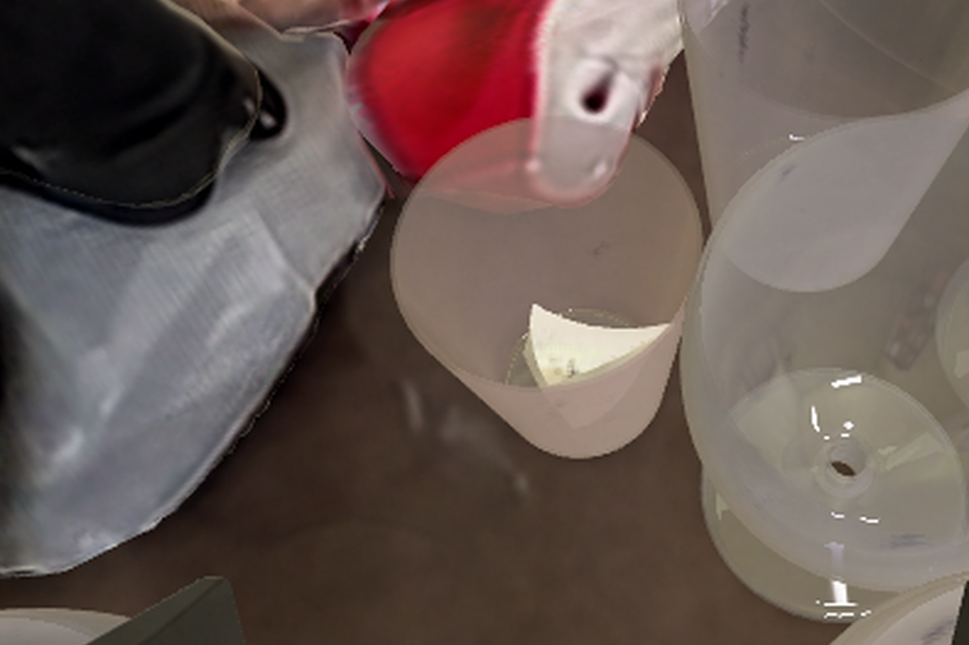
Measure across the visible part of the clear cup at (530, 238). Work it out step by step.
True size ≈ 6.6 cm
Edges: (441, 159), (672, 366)
Apparent size = √((672 - 441)² + (366 - 159)²) = 310 px
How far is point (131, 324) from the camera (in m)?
0.23
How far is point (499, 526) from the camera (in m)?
0.25
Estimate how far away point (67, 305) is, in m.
0.23
